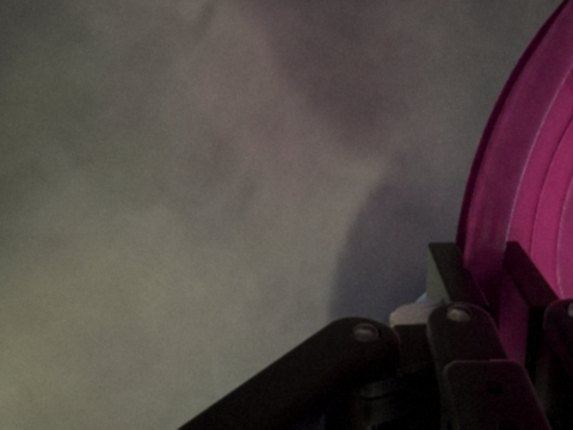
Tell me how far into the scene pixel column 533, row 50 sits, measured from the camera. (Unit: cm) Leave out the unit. 15.6
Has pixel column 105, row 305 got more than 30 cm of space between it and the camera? No
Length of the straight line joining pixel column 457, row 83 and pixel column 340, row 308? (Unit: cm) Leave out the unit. 11.3
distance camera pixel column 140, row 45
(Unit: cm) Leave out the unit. 21.6
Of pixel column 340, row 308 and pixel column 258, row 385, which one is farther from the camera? pixel column 340, row 308
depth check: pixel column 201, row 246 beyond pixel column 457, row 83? No
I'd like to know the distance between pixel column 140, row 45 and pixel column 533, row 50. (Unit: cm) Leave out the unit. 12.3
